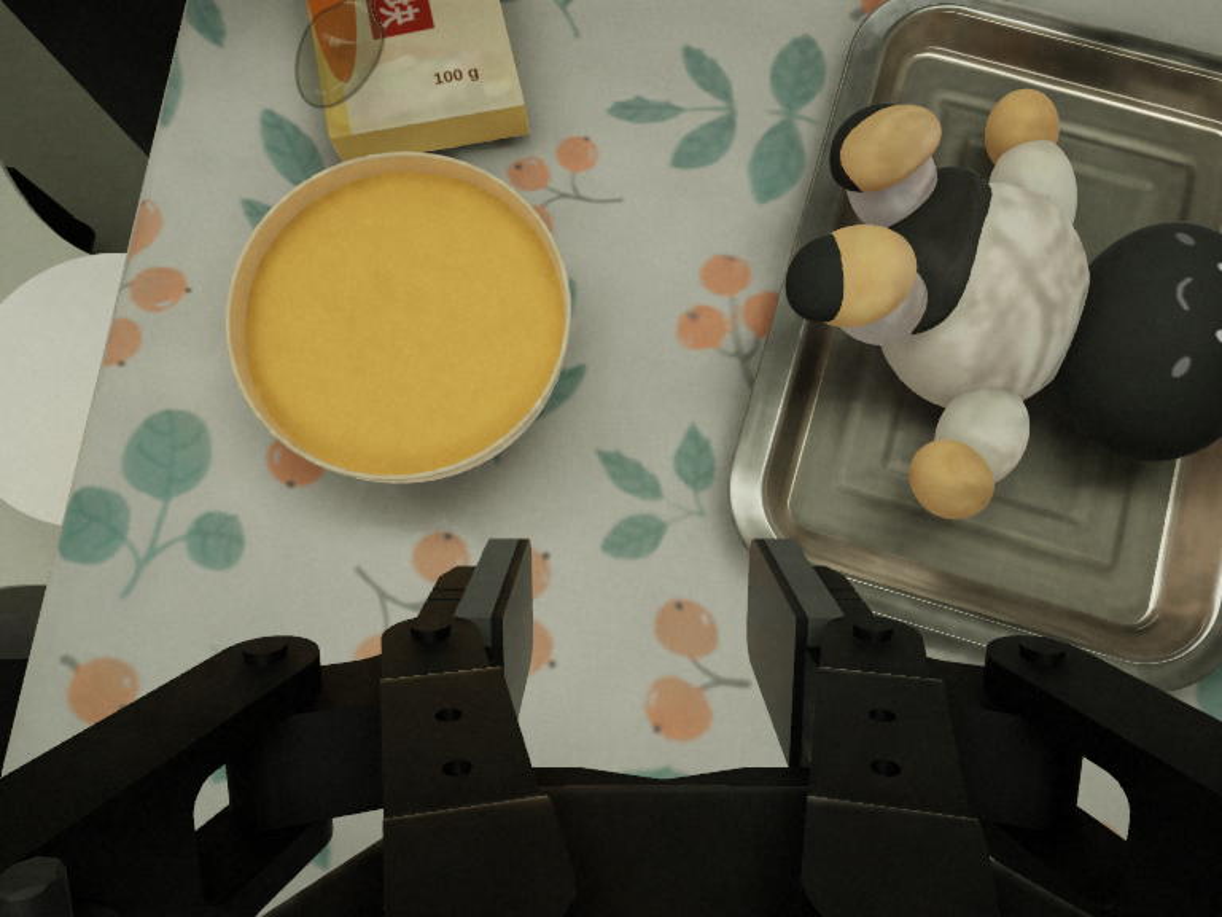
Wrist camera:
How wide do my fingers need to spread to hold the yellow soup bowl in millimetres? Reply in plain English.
117 millimeters
